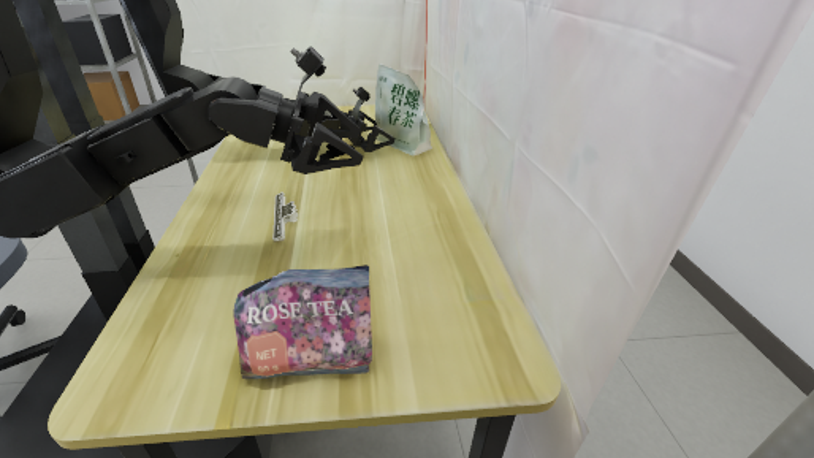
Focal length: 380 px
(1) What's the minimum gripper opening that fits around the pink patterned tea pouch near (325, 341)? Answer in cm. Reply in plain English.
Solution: I'd estimate 15.8 centimeters.
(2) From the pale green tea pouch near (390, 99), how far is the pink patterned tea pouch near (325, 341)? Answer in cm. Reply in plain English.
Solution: ~65.7 centimeters
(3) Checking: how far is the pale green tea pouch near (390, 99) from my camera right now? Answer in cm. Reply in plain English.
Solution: 97.3 centimeters from the camera.
